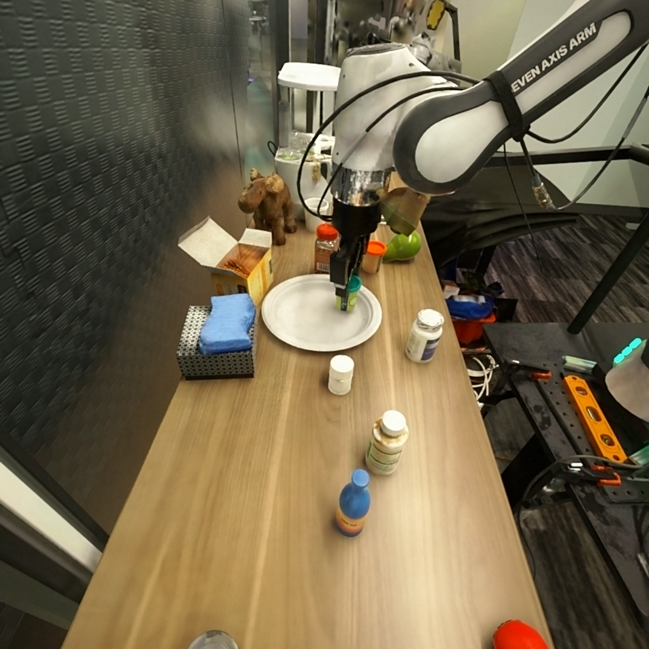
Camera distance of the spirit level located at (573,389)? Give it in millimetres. 742
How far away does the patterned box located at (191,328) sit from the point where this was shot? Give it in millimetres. 552
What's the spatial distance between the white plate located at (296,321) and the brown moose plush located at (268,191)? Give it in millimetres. 287
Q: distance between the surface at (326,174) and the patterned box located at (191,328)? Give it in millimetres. 313
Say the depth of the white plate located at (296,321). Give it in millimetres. 663
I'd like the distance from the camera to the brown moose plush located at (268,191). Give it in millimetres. 748
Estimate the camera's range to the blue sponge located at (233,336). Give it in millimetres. 506
